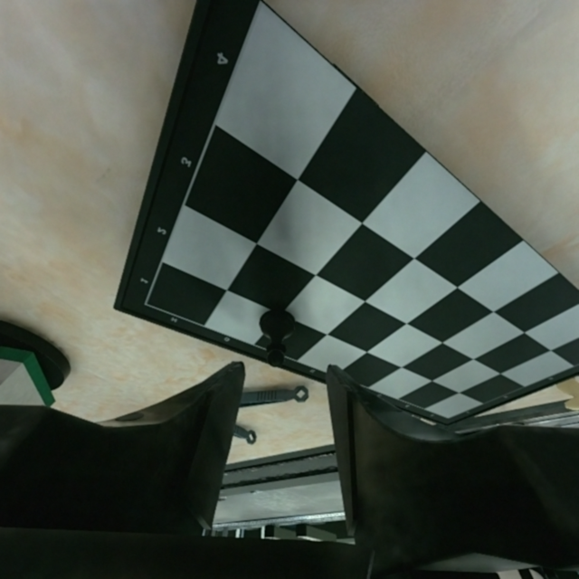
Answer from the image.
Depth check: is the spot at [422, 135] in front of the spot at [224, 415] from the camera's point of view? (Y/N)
N.
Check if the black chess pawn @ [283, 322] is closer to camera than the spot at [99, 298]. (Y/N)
Y.
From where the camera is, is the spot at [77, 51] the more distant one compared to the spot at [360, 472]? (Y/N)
Y.
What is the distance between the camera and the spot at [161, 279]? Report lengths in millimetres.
140
